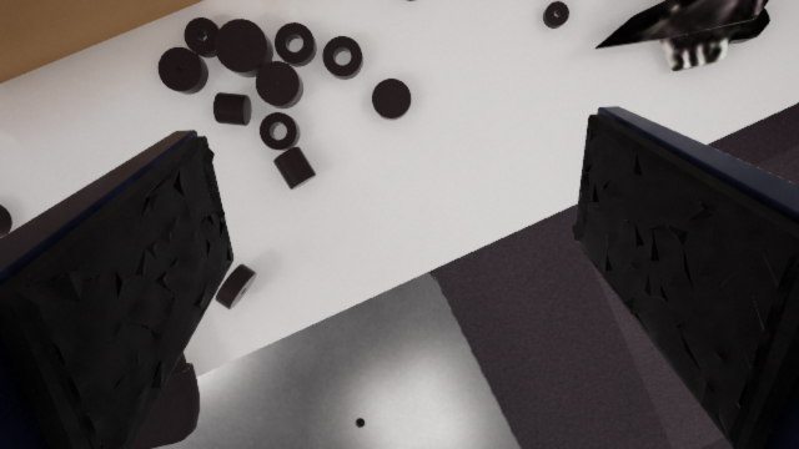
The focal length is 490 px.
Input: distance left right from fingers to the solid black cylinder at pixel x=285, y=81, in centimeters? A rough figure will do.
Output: Looks like 5 cm left.
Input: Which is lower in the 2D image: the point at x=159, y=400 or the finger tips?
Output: In the 2D image, the point at x=159, y=400 appears lower than the finger tips.
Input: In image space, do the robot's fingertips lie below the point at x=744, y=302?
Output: No.
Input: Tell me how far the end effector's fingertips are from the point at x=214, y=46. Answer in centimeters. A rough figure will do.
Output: Estimated at 20 cm.
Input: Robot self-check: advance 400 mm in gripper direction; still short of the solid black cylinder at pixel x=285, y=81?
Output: No
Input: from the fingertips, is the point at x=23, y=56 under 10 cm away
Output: No
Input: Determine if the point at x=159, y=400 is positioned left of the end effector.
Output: Yes
